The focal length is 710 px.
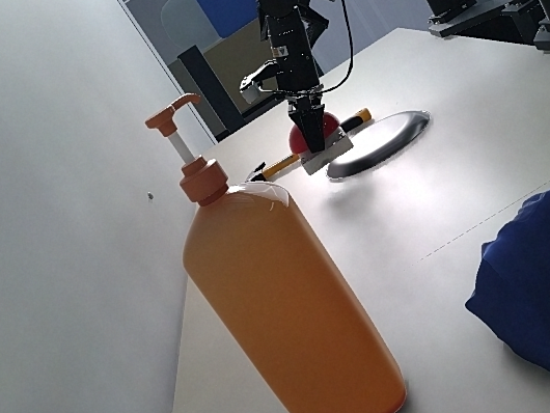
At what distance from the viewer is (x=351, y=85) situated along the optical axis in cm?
175.1

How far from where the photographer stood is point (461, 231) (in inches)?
30.12

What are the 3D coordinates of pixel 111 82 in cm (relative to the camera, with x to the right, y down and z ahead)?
(-35.1, -26.7, 152.8)

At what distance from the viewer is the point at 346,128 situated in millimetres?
1369

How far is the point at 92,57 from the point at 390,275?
0.97 m

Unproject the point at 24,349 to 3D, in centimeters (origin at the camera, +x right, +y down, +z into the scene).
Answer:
(-20.5, 11.7, 58.4)

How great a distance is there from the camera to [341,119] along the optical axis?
4.931 ft

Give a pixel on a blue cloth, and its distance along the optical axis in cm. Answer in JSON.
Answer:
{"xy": [538, 259], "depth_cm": 50.1}

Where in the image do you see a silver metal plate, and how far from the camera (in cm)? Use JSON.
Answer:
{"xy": [364, 158], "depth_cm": 112.6}

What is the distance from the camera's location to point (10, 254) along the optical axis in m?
0.66

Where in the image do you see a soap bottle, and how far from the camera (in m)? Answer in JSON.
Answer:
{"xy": [311, 346], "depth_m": 0.538}

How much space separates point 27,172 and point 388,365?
18.67 inches

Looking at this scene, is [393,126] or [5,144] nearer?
[5,144]

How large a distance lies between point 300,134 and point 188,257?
601mm

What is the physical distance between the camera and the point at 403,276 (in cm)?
75.0

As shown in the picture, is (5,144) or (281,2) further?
(281,2)

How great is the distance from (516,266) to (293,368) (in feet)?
0.59

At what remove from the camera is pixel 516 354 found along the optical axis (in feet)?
1.78

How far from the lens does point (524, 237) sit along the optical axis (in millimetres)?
514

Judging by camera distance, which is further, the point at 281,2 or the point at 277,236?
the point at 281,2
